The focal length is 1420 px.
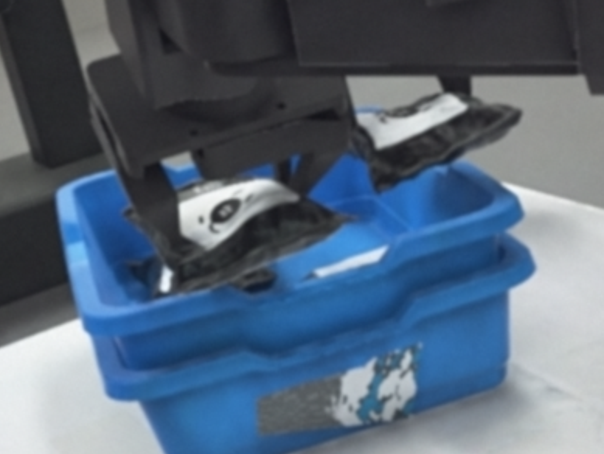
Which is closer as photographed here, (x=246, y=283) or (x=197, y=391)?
(x=197, y=391)

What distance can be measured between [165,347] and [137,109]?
0.487ft

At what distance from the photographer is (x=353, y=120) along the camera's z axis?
2.545ft

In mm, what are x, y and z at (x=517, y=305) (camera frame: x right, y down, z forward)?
(135, 49, 887)

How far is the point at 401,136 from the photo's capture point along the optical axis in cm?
75.7

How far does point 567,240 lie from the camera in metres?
0.978

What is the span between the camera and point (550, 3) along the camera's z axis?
0.449 meters

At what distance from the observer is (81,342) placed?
101.2 cm

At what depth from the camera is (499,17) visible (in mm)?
459

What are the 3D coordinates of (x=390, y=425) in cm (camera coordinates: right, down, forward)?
(4.8, 10.8, 76.8)

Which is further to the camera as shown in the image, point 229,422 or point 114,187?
point 114,187

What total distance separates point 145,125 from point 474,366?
0.248 meters

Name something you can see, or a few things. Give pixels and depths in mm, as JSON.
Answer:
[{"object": "black packet", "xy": [381, 140], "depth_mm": 758}, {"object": "blue bin", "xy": [311, 391], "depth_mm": 739}]

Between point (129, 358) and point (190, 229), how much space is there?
8.3cm

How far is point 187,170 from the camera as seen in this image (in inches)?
39.23

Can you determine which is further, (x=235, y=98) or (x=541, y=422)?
(x=541, y=422)

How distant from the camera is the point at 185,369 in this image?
2.315 feet

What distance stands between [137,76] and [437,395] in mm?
271
